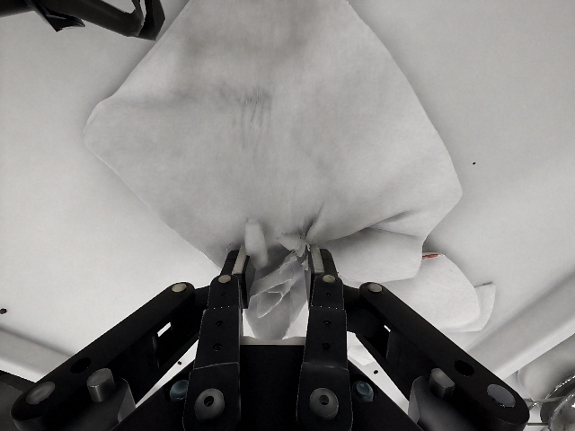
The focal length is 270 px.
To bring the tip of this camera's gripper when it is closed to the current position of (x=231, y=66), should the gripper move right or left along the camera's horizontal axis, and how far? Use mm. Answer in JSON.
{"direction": "left", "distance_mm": 22}

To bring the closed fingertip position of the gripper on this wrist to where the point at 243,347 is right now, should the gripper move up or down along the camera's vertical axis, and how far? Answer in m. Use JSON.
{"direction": "down", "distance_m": 0.019}

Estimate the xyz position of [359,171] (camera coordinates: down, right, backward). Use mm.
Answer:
(-22, 36, -134)

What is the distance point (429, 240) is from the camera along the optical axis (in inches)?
7.47

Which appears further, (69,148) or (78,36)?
(69,148)

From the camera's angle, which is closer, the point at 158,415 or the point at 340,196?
the point at 158,415

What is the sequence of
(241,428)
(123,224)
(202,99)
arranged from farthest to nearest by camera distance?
(123,224) > (202,99) > (241,428)

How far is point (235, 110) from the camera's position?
13.7cm

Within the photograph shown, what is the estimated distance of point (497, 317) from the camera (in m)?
0.22

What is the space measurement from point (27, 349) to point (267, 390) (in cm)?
26.5

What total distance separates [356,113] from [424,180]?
0.05 metres

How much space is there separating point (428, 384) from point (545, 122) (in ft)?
0.56

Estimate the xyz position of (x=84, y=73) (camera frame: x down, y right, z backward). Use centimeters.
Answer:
(-7.9, -11.4, -14.9)

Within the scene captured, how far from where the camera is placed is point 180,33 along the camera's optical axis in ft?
0.41

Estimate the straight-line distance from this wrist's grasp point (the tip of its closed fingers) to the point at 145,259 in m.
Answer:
0.11

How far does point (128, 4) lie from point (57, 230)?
0.15 meters

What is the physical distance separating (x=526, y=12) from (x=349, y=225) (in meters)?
0.14

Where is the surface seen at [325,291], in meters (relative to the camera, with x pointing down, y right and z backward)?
(0.031, 0.016, -0.110)

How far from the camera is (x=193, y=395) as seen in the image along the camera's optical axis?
0.207 ft

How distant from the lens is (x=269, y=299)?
0.514ft

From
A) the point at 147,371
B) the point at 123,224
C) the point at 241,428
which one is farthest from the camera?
the point at 123,224

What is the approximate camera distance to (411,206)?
0.14m

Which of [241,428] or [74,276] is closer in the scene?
[241,428]

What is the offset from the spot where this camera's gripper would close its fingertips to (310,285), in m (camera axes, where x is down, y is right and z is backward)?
(0.010, 0.016, 0.036)

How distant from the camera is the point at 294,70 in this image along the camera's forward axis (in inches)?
4.91

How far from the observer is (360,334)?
113mm

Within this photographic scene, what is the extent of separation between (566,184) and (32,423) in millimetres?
275
